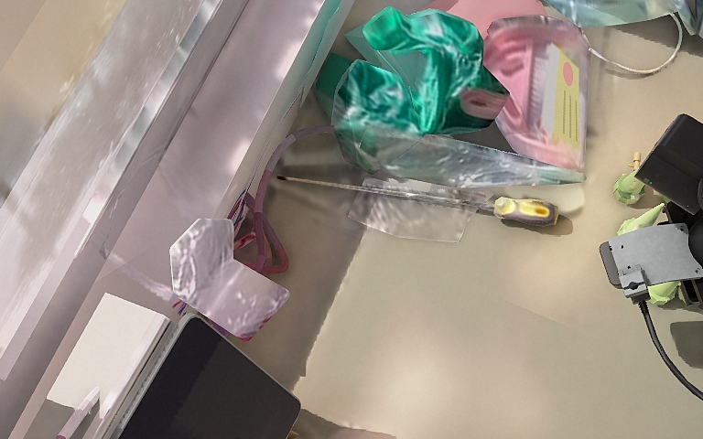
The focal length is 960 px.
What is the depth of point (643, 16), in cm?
111.6
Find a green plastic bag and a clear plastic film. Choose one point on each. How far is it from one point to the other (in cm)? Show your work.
Green plastic bag: at (437, 74), depth ≈ 96.0 cm
Clear plastic film: at (405, 217), depth ≈ 103.2 cm
Gap across the image ≈ 14.6 cm
Depth gap = 103.2 - 96.0 = 7.2 cm
Total distance = sqrt(gap across the image^2 + depth gap^2) = sqrt(14.6^2 + 7.2^2) = 16.3 cm
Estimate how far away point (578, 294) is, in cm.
101.5
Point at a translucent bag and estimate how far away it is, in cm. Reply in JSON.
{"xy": [215, 286], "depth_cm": 83.2}
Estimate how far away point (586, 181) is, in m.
1.060
